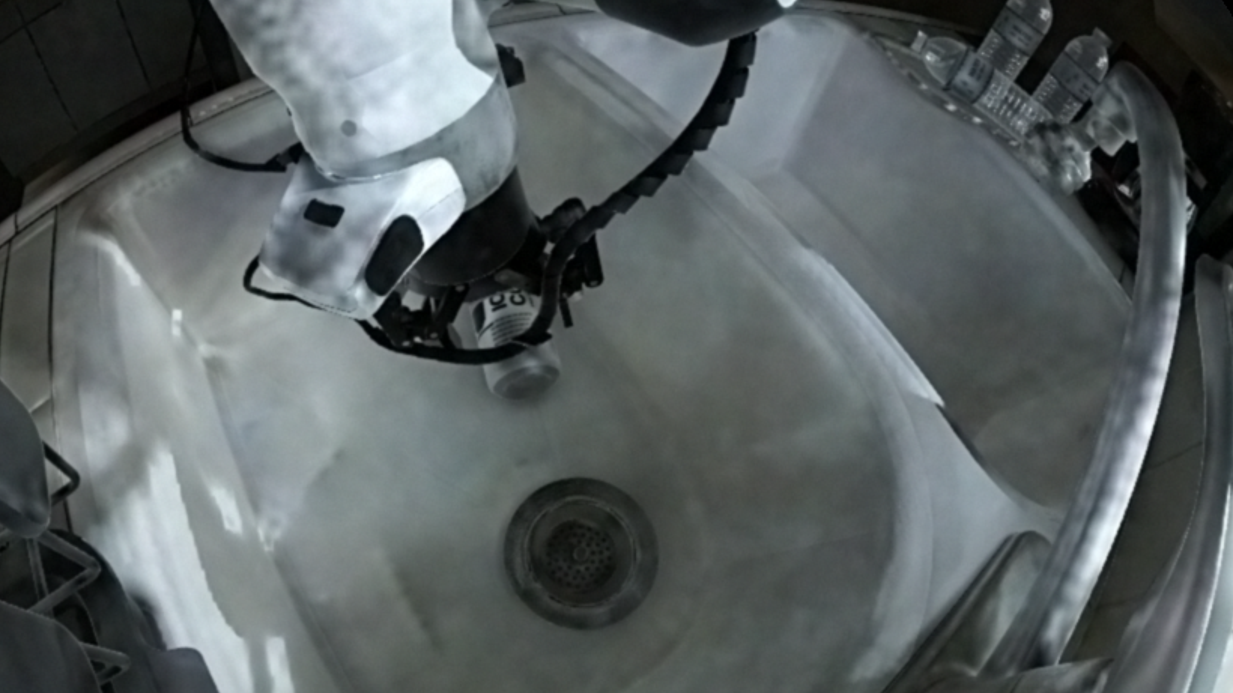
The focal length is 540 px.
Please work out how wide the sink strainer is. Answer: 0.082m.
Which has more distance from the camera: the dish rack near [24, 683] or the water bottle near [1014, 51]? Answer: The water bottle.
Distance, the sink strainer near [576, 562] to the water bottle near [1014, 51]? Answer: 0.773m.
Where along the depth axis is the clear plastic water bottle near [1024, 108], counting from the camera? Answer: 0.388m.
